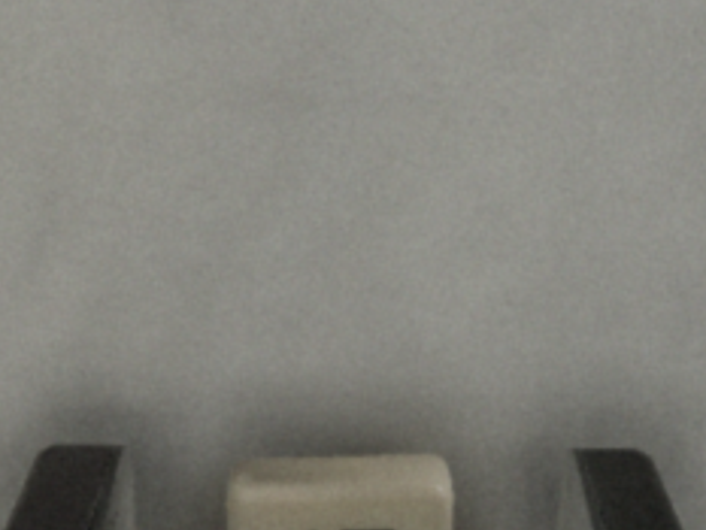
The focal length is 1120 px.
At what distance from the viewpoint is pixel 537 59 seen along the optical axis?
84 millimetres

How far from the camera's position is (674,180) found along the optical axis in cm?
8.8

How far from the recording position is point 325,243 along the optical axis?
0.295 feet

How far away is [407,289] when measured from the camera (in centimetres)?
9.2

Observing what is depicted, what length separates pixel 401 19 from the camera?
82 millimetres

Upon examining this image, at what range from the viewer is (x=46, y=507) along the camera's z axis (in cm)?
8.2

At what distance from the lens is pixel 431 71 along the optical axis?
3.31 inches

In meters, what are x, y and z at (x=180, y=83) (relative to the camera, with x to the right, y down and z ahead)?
(-0.013, -0.014, 0.084)

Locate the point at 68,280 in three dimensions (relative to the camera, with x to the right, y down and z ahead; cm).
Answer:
(-2.3, 0.1, 9.1)

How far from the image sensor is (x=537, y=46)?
8.3 cm

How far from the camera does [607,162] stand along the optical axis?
0.287ft

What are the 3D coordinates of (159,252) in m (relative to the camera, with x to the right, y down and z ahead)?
(-0.016, -0.001, 0.090)
